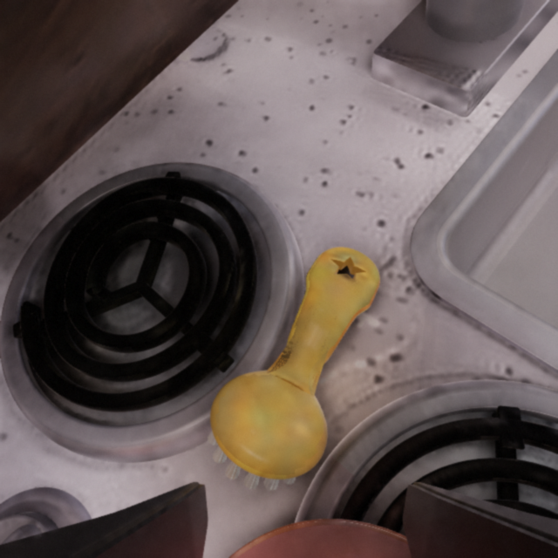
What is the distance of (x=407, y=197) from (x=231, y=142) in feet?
0.305

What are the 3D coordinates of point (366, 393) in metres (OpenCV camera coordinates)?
(0.032, 0.042, 0.173)

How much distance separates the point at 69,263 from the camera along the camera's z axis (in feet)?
0.682

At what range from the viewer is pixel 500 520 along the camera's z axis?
0.200 feet

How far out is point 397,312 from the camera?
0.604 feet

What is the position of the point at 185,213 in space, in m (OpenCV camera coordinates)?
(-0.040, -0.028, 0.202)

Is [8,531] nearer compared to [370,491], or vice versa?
[370,491]

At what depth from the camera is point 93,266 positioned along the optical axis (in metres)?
0.199

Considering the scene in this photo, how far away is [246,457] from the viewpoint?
14.1 cm

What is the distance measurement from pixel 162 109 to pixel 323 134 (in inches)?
3.69

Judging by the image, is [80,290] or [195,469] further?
[80,290]

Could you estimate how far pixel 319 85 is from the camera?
0.244 meters

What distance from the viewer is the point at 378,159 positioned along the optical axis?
0.711 ft

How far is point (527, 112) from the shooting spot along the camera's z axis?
0.684ft

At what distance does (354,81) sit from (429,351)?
0.144 m

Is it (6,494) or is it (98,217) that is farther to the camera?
(98,217)

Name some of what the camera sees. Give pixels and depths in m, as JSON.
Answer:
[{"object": "yellow dish brush", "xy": [268, 418], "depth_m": 0.146}]

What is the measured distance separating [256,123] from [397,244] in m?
0.099
